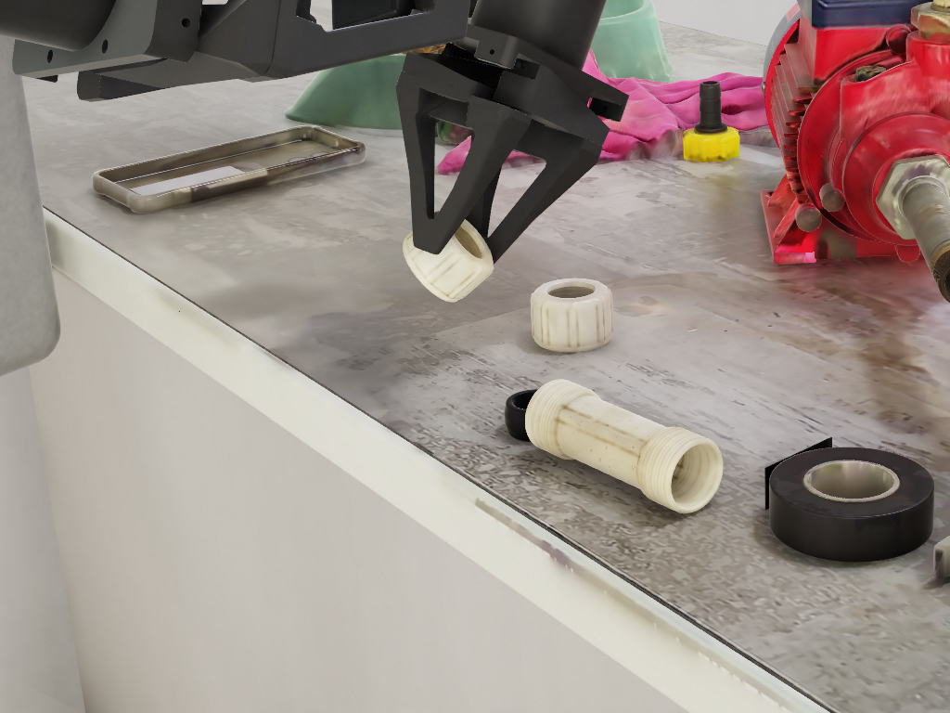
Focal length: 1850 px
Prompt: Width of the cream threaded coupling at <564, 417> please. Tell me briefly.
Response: roughly 1.0 in

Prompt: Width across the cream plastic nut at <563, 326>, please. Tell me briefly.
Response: Best guess: 1.6 in.

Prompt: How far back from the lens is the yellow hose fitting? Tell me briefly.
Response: 45.7 in from the camera.

